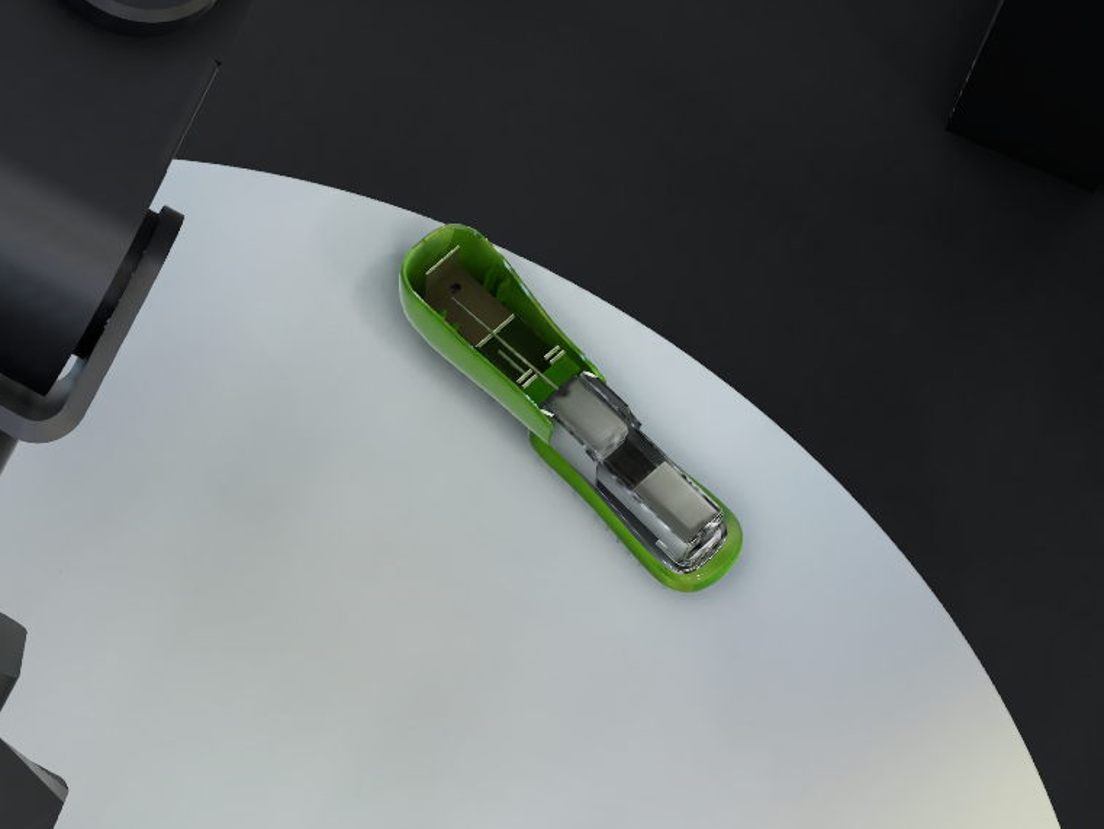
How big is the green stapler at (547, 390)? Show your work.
Real size ≈ 11.7 cm
Endpoints: (415, 243), (718, 580)
Apparent size = √((718 − 415)² + (580 − 243)²) = 453 px
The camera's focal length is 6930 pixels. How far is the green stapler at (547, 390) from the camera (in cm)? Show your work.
Distance from the camera = focal length × real size / apparent size = 6930 × 11.7 / 453 = 179.0 cm
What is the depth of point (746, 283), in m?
2.111
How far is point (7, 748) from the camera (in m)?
1.470
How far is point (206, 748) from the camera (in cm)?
174.6
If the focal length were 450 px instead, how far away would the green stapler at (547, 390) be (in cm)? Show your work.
Distance from the camera = focal length × real size / apparent size = 450 × 11.7 / 453 = 11.6 cm
